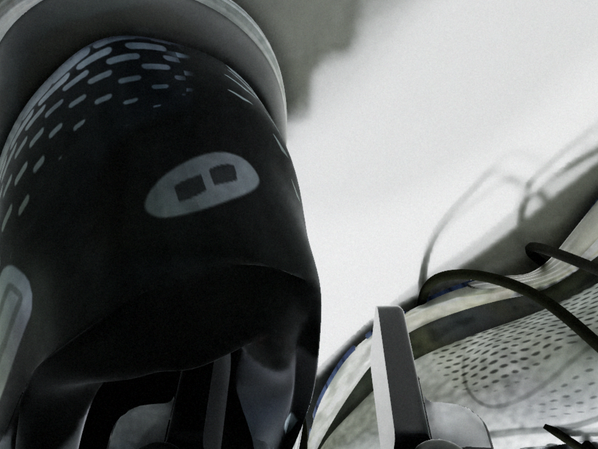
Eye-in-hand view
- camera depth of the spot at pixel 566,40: 0.20 metres
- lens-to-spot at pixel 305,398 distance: 0.15 metres
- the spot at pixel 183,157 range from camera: 0.10 metres
